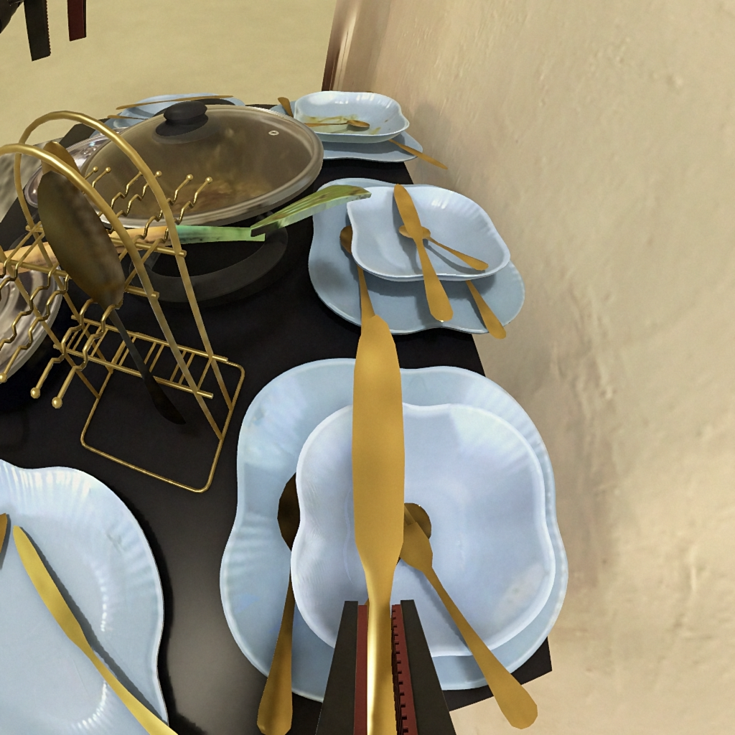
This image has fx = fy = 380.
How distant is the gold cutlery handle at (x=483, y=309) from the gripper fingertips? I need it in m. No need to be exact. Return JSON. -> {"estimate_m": 0.32}
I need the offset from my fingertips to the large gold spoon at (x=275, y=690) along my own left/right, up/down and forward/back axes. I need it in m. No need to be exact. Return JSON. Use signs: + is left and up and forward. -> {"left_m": 0.06, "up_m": -0.10, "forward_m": 0.05}
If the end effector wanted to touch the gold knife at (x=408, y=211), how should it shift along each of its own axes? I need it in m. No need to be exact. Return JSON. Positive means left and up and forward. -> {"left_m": -0.04, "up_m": 0.25, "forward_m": 0.29}
